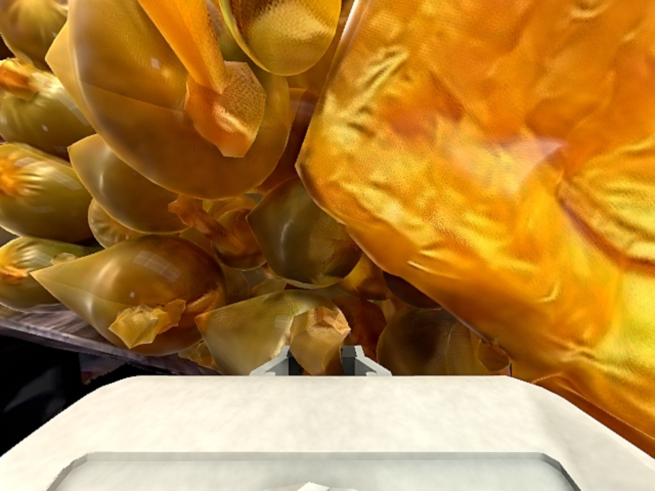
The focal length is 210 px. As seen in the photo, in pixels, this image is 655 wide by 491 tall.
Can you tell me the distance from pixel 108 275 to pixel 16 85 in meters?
0.266

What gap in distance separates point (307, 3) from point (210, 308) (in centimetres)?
24.6

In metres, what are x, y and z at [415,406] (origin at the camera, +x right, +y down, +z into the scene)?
(0.034, 0.063, 0.083)

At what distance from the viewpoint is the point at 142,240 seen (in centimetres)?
20.5

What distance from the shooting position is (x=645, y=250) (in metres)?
0.126

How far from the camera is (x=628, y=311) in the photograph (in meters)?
0.122

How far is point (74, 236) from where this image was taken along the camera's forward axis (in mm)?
294

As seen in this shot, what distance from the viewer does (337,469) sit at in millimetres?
64

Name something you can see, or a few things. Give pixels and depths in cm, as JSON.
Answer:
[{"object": "amber tied bag", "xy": [216, 132], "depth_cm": 10.4}]

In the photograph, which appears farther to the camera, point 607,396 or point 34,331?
point 34,331

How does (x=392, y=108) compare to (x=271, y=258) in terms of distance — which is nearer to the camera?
(x=392, y=108)

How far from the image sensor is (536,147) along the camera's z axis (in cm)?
12.9

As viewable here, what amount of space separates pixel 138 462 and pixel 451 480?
9.3 cm

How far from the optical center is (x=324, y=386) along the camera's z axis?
94mm

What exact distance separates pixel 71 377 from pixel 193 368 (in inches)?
57.35

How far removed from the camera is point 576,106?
125 mm

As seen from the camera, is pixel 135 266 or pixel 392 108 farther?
pixel 135 266

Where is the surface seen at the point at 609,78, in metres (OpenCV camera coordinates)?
(0.155, -0.092, 0.118)
